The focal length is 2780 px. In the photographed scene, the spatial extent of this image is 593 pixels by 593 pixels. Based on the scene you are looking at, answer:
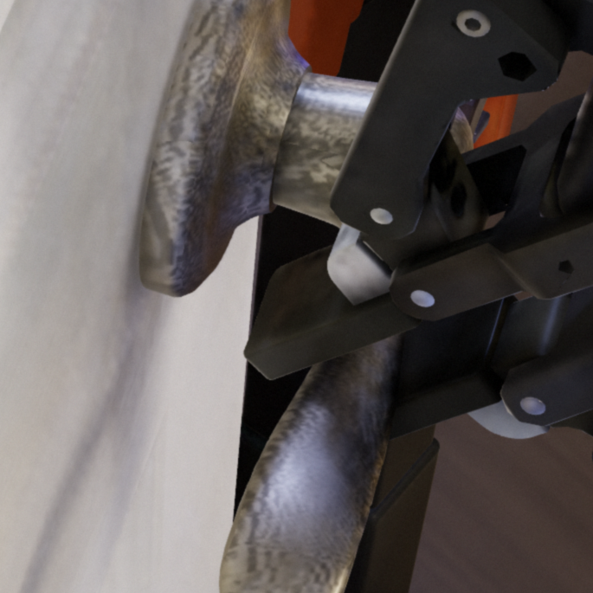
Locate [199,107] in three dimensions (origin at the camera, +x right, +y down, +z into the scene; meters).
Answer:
(-0.017, -0.033, 0.480)

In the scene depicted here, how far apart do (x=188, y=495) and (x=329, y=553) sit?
0.688ft

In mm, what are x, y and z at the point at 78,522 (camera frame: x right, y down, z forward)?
(-40, 42, 514)

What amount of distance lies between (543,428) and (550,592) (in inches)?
41.91

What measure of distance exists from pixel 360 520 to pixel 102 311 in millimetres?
60

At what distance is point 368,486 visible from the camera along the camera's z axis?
0.462 metres

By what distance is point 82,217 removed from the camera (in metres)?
0.439

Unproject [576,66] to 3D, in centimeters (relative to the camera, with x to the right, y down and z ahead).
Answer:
(17.6, -14.5, 174.5)

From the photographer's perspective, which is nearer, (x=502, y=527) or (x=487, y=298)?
(x=487, y=298)

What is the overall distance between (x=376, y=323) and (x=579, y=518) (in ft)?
3.637

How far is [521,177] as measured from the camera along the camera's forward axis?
44.8 centimetres

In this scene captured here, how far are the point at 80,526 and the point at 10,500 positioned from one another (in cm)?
7.5

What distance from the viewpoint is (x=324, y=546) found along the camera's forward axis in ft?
1.481

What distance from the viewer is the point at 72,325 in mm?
455

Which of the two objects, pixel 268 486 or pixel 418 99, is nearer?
pixel 418 99

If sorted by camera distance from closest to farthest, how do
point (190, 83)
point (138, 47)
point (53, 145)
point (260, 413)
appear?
1. point (53, 145)
2. point (138, 47)
3. point (190, 83)
4. point (260, 413)

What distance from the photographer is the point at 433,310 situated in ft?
1.497

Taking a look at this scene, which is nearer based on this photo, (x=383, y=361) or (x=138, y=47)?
(x=138, y=47)

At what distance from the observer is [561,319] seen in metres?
0.473

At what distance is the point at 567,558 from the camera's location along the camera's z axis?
154.4 centimetres

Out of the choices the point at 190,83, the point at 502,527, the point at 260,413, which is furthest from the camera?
the point at 502,527

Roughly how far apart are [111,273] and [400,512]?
82.1 cm

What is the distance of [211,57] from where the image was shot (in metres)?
0.481
